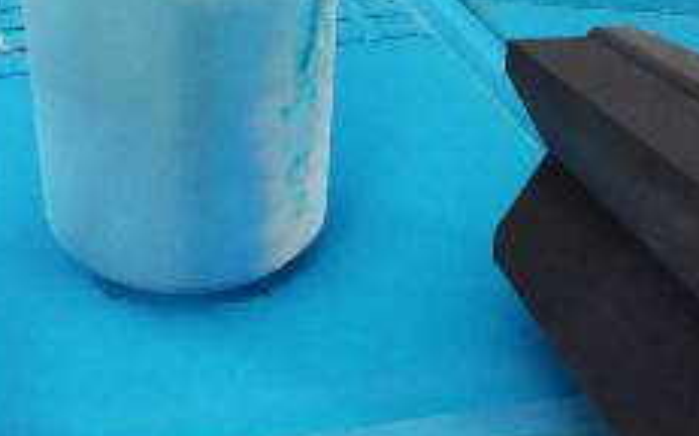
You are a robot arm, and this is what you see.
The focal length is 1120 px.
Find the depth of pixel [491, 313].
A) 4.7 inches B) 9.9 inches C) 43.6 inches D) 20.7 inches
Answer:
A) 4.7 inches
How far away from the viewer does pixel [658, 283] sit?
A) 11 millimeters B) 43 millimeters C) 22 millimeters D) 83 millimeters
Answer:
D) 83 millimeters
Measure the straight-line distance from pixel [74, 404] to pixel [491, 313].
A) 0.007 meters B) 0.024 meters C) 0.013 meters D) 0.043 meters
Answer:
D) 0.043 meters
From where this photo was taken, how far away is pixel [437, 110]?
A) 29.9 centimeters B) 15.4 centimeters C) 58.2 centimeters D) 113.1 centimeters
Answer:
B) 15.4 centimeters
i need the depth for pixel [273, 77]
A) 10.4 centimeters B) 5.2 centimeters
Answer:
A) 10.4 centimeters
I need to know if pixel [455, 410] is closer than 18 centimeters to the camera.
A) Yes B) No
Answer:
A) Yes
